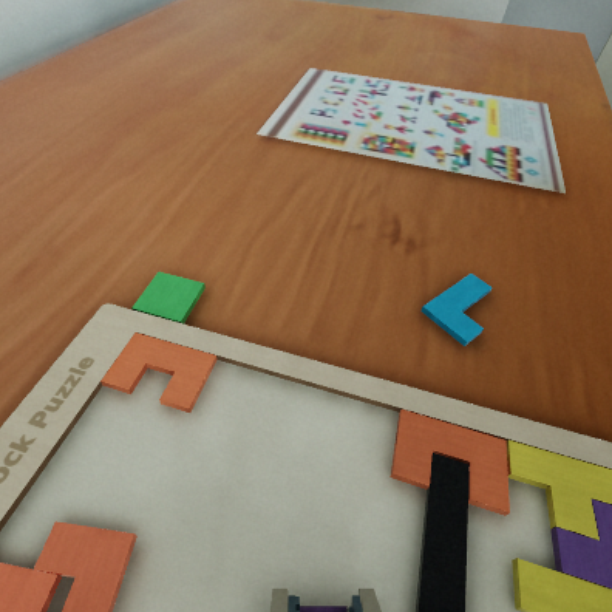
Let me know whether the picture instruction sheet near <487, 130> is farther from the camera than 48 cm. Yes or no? No.
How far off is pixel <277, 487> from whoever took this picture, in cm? About 17 cm from the camera.
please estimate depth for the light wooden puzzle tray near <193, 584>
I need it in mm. Looks like 144 mm.
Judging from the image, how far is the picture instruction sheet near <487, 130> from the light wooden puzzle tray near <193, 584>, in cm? Roughly 40 cm.
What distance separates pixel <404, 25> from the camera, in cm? Roughly 59 cm from the viewpoint.
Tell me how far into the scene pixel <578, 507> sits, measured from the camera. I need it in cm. 17 cm.
